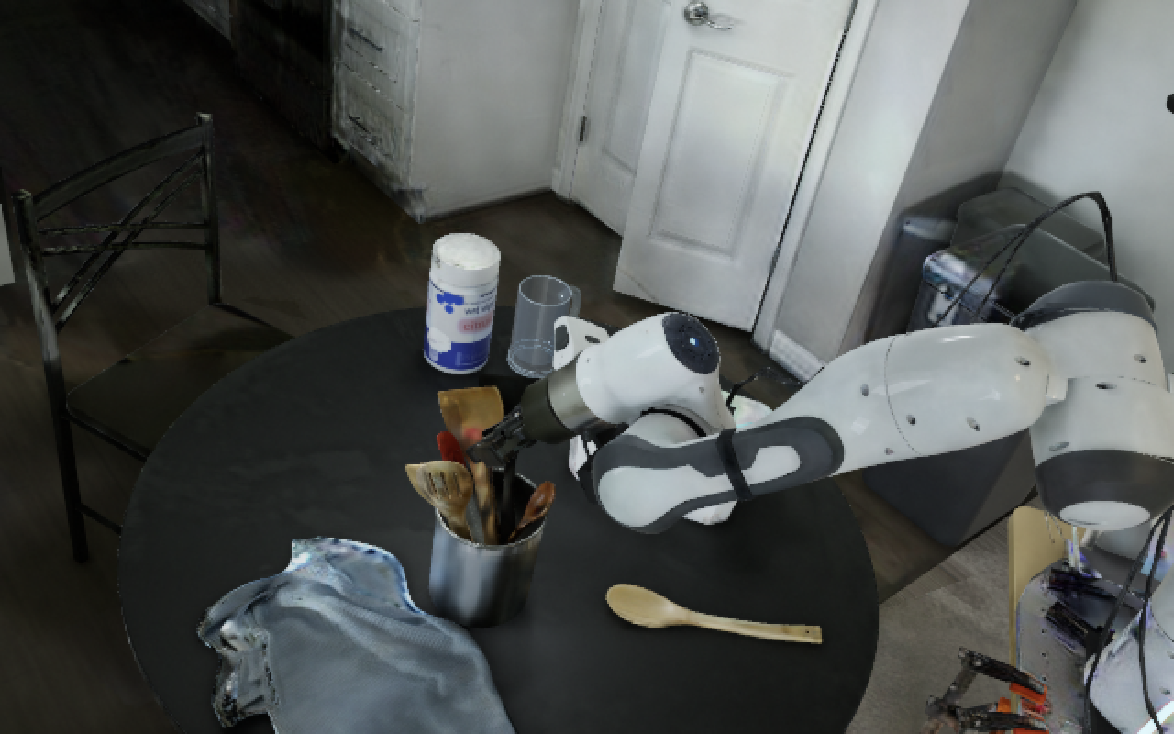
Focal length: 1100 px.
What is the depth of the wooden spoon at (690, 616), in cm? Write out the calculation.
Real size ≈ 27.1 cm
Edges: (607, 598), (803, 642)
Size in the image = √((803 - 607)² + (642 - 598)²) = 201 px
Depth = focal length · real size / size in the image = 1100 · 27.1 / 201 = 148.3 cm
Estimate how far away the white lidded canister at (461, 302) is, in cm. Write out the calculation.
Real size ≈ 23.2 cm
Edges: (455, 374), (467, 233)
Size in the image = √((467 - 455)² + (374 - 233)²) = 142 px
Depth = focal length · real size / size in the image = 1100 · 23.2 / 142 = 179.7 cm
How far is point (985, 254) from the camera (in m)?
2.573
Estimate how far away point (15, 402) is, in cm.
267.6
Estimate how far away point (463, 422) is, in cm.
139.9
